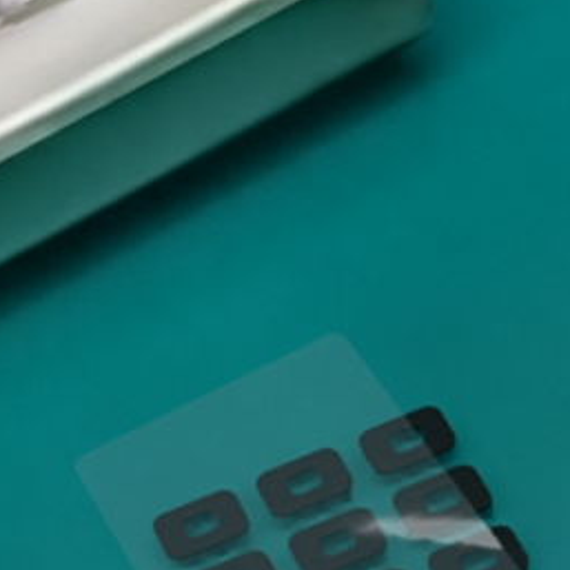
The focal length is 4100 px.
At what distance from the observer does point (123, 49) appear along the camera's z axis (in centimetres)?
53.7

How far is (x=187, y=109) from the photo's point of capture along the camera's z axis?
21.26 inches

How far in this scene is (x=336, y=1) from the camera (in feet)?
1.78

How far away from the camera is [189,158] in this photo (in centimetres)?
54.6

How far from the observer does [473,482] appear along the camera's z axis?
499 millimetres

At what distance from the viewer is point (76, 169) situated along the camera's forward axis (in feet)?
1.76

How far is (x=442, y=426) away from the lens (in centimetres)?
50.7

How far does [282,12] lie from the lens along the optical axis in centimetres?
53.8

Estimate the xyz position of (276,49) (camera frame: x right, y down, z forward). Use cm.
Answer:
(-0.1, -3.1, 54.2)

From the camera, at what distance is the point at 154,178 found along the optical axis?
54.5cm

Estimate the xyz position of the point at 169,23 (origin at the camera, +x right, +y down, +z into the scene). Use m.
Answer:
(-0.015, -0.034, 0.539)
